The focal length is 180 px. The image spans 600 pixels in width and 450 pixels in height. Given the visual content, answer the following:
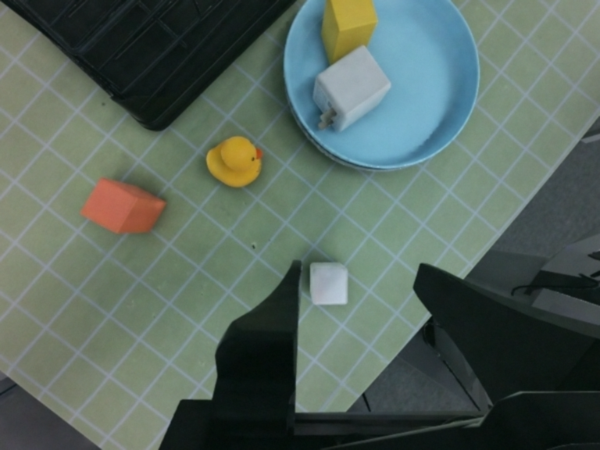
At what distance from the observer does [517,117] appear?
205 mm

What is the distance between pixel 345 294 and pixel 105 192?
0.735 feet

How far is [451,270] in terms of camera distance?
0.201 metres

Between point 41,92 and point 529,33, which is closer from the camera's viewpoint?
point 41,92

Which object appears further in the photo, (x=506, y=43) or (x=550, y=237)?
(x=550, y=237)

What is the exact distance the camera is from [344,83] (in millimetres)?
153

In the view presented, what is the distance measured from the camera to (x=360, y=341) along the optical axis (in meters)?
0.196

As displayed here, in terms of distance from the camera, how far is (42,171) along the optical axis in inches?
7.20

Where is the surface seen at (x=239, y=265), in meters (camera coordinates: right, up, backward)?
(-0.064, -0.042, -0.191)

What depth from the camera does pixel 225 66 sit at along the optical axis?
7.28 inches

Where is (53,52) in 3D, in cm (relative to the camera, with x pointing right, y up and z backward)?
(-25.1, 17.5, -18.4)

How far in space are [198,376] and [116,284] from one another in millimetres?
128

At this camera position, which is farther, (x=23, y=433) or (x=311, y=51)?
(x=23, y=433)

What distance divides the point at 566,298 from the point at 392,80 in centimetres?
44.1

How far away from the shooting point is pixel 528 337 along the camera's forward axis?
2.61 inches

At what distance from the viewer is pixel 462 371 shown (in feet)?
1.434

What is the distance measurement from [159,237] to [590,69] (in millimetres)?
518
